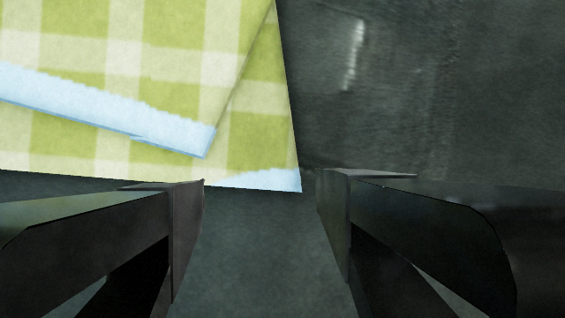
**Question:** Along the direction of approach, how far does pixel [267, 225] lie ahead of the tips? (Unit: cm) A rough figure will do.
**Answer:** ~6 cm

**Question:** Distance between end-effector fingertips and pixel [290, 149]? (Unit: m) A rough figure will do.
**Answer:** ~0.07 m

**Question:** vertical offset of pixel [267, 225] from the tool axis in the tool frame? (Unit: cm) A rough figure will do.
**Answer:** down: 6 cm

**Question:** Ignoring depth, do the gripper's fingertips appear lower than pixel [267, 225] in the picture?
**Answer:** no

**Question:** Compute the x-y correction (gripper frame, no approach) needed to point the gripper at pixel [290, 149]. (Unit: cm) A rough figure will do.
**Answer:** right: 1 cm, then down: 2 cm

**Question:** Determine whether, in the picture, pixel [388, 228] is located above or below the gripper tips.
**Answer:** below

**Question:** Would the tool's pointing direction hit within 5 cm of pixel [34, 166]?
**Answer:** no

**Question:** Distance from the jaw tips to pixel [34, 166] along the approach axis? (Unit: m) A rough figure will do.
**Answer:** ~0.06 m

